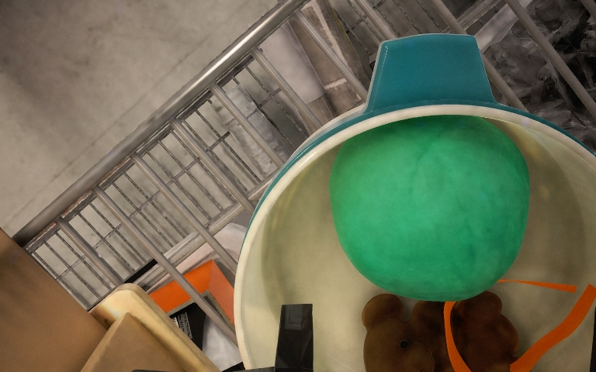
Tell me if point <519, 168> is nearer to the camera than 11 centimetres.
no

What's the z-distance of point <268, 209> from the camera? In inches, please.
8.0

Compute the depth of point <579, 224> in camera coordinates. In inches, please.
10.0

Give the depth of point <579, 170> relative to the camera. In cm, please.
22.1

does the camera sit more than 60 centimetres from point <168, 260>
no

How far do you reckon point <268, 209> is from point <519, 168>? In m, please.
0.075

